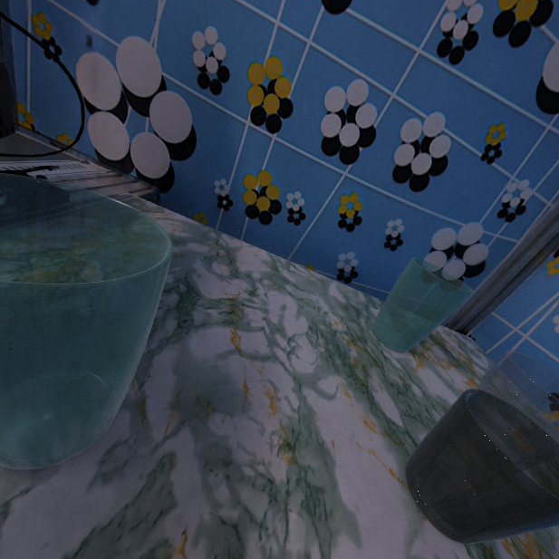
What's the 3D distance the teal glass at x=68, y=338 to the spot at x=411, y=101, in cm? ~56.1 cm
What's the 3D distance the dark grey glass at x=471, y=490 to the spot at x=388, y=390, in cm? ~12.9 cm
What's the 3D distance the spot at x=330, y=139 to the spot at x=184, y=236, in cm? ~31.0 cm
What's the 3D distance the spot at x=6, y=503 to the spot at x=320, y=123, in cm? ~55.2 cm
